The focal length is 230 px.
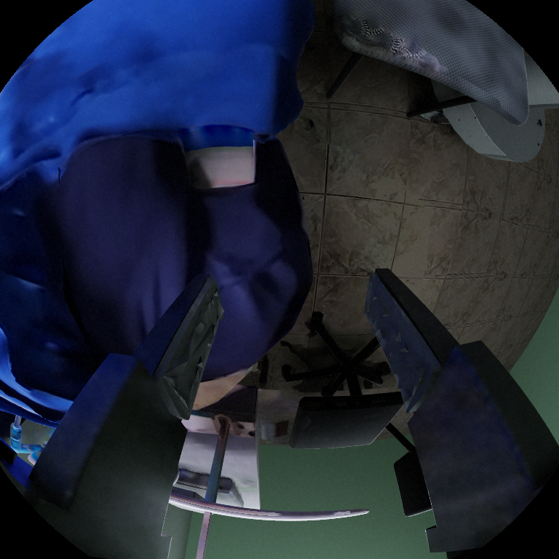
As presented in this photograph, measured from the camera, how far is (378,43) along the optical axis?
0.592 feet

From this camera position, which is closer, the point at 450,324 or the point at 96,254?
the point at 96,254

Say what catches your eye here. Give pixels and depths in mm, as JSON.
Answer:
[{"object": "swivel chair", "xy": [318, 423], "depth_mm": 752}]

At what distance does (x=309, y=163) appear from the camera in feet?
2.547

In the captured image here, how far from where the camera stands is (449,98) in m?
0.416

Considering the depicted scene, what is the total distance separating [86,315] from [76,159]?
82 mm

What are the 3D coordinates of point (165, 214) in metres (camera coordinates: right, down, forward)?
(-0.047, -0.027, 0.085)

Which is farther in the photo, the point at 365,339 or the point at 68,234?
the point at 365,339

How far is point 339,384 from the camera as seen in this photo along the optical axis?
115.8 centimetres

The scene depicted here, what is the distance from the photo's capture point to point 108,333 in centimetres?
10.2

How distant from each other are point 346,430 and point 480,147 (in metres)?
1.189

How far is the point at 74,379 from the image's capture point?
8.7cm

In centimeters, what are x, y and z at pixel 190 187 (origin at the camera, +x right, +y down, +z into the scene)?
(-3.9, -4.1, 9.1)

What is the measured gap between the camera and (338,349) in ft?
3.420

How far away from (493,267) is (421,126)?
912mm

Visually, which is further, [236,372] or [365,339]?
[365,339]

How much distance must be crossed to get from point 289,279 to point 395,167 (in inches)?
35.61

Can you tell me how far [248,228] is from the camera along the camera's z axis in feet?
0.332
